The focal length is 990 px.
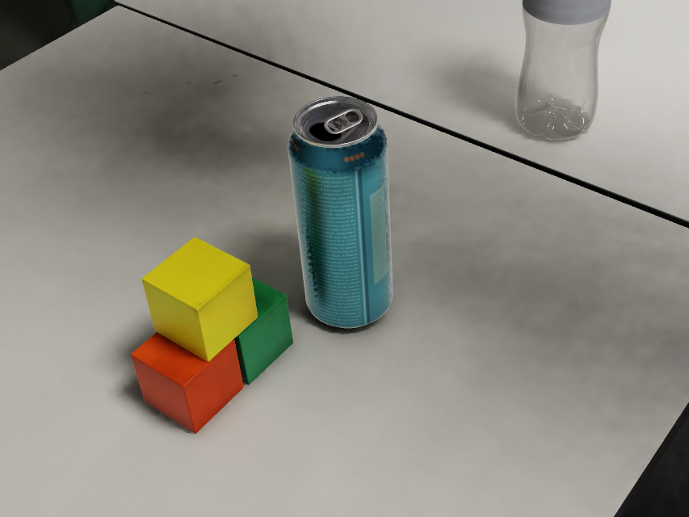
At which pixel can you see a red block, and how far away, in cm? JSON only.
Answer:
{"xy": [164, 376], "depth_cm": 64.0}

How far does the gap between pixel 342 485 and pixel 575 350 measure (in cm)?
19.6

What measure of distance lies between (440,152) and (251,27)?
0.985 feet

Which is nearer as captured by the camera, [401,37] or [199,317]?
[199,317]

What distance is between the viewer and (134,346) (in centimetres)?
72.8

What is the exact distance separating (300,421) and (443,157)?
0.31m

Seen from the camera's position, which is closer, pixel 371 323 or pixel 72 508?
pixel 72 508

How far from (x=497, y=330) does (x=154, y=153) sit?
368 mm

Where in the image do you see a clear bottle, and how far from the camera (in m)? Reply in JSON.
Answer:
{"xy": [557, 102], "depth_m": 0.850}

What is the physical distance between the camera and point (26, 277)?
79.0cm

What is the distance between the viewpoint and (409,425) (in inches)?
26.00

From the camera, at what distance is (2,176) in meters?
0.89

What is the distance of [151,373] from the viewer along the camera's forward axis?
0.65 metres

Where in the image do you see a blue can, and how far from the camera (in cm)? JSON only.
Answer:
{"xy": [358, 179], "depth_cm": 62.9}

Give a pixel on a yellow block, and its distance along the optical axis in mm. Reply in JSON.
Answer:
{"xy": [201, 317], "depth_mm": 619}

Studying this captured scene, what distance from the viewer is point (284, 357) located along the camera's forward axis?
0.71 m

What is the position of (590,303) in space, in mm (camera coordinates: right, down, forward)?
(183, 33, 733)

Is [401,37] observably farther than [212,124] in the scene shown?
Yes

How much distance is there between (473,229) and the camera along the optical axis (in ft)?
2.63

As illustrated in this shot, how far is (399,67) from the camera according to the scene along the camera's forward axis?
987 millimetres

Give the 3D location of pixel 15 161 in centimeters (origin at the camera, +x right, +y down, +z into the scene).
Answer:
(-29.7, -8.7, 90.6)
